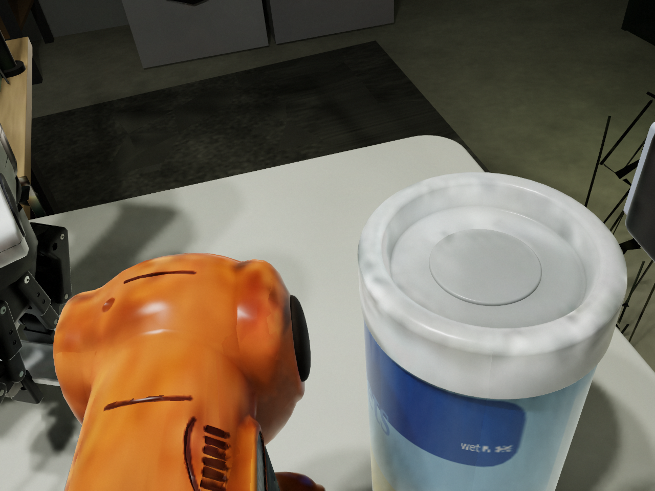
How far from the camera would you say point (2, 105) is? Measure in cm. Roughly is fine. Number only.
115
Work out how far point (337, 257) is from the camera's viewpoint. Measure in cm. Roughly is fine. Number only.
54
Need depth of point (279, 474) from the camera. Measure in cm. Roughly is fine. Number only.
31
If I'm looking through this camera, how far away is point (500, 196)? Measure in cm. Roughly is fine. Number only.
26
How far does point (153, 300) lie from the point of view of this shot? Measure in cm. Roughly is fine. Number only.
16
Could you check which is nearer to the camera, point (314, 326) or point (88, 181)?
point (314, 326)
